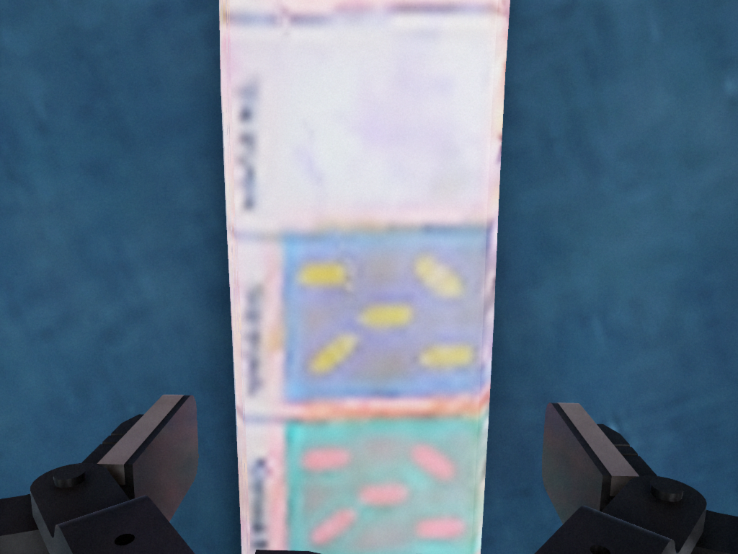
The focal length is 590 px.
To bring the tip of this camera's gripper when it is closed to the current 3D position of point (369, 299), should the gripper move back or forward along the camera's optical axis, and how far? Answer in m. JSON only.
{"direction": "forward", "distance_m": 0.023}

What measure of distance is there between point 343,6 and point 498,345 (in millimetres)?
123

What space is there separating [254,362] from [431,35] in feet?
0.349

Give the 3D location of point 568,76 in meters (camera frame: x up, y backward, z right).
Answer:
(0.066, -0.195, 0.065)

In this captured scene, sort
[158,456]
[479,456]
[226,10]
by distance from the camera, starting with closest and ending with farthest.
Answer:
[158,456]
[226,10]
[479,456]

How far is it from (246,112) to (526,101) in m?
0.092

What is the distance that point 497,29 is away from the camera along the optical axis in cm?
16.1

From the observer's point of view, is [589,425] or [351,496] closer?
[589,425]

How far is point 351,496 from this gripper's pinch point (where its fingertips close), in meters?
0.048

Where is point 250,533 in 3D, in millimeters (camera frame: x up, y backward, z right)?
(-82, -191, -38)

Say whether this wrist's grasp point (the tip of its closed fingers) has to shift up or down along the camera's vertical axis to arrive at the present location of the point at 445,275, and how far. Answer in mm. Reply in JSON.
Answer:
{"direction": "up", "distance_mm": 38}

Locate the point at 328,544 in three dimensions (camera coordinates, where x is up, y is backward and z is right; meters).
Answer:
(-0.086, -0.191, -0.013)

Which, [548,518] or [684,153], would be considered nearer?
[684,153]

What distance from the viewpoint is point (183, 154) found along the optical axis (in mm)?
202

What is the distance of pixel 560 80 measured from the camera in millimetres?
195

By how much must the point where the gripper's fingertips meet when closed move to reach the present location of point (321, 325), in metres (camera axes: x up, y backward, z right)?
(0.023, -0.025, -0.014)

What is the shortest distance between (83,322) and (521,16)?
18.3 cm

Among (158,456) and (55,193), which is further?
(55,193)

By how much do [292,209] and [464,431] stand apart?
0.085 m

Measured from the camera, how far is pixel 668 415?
0.216 meters

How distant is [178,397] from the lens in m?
0.140

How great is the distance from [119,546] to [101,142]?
16.0 cm

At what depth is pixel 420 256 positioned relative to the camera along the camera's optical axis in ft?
0.566

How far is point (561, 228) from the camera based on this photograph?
8.03 inches

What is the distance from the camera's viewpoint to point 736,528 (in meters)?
0.099

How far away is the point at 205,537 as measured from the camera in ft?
0.751

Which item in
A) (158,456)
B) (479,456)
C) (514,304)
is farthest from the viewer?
(514,304)
